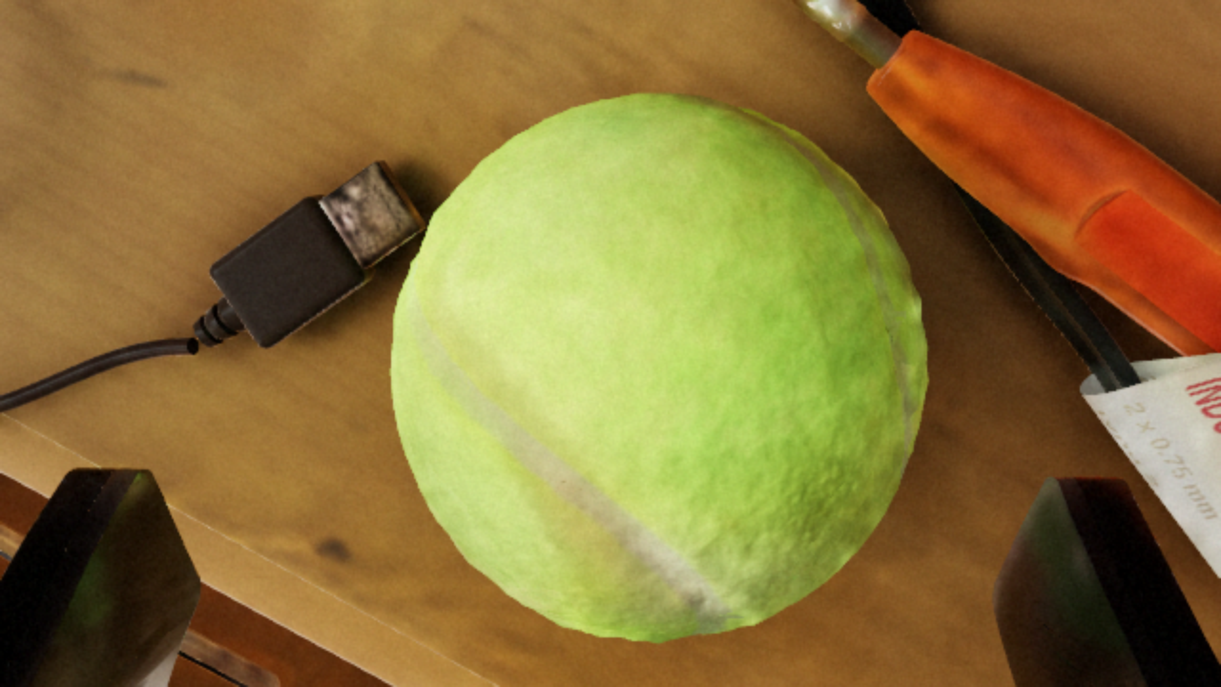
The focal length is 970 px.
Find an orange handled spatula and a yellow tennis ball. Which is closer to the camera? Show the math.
Orange handled spatula: pixel (966, 128), depth ≈ 12.5 cm
Yellow tennis ball: pixel (573, 325), depth ≈ 8.7 cm
Comparison: 8.7 < 12.5
Closer to the camera: yellow tennis ball
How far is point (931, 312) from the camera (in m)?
0.147
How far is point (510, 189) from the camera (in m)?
0.095
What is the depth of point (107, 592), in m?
0.083
